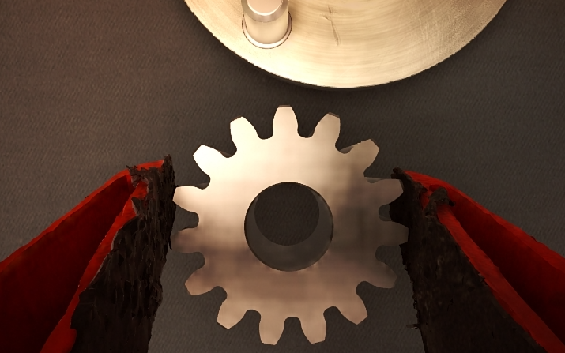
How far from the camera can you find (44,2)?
16.6 cm

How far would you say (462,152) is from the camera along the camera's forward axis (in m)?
0.168

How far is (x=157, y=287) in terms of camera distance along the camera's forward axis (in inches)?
2.63

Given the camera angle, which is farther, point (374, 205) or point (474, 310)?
point (374, 205)

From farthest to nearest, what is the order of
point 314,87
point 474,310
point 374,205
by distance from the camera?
1. point 314,87
2. point 374,205
3. point 474,310

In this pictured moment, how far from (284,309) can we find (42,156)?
13.0 centimetres

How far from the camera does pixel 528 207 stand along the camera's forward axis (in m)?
0.168

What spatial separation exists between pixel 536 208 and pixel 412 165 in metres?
0.049

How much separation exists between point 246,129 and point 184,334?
0.384 feet

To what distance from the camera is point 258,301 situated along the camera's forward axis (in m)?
0.078

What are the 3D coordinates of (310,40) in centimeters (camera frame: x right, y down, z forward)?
(1.0, -4.8, 15.9)

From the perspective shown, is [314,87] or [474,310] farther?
[314,87]

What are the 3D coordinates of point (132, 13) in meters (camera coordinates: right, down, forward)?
(-0.056, -0.061, 0.166)

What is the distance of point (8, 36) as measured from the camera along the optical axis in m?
0.166

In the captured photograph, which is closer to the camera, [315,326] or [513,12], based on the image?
[315,326]

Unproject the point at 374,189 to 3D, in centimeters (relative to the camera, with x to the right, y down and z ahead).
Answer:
(1.6, 0.2, 7.8)

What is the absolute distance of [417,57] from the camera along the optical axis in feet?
0.522

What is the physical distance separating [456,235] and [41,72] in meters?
0.162

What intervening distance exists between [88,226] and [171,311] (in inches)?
4.39

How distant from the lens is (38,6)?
6.53 inches

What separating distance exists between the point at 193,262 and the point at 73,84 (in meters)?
0.081

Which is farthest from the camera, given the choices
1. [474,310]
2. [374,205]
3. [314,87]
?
[314,87]

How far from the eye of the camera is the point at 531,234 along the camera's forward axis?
169mm
